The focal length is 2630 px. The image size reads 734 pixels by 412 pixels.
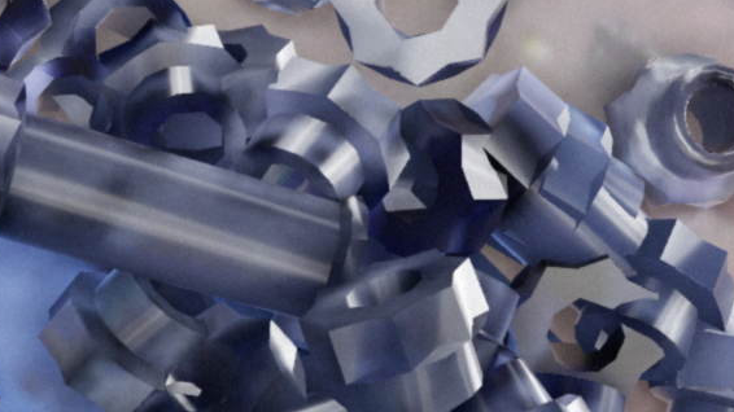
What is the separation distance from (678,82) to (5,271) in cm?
8.1

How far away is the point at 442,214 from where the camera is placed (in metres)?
0.289

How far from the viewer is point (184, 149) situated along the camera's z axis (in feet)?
0.950

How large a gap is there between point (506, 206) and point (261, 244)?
3.2cm

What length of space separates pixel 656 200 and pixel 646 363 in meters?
0.025

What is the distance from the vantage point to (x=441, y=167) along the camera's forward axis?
0.948 feet

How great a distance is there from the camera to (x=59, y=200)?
269 mm

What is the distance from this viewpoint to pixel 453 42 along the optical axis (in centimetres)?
27.6

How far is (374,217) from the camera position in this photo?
29.6 cm

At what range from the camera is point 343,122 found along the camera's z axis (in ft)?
0.926

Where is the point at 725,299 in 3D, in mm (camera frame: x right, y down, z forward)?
(41, 11, 304)

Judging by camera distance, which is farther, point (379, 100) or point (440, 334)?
point (379, 100)

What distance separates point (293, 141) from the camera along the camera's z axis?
281 millimetres

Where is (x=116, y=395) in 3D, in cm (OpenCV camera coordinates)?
(-2.6, 2.0, 27.7)

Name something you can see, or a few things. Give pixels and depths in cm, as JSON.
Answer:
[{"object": "flanged metal collar", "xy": [654, 152], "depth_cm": 31.2}]
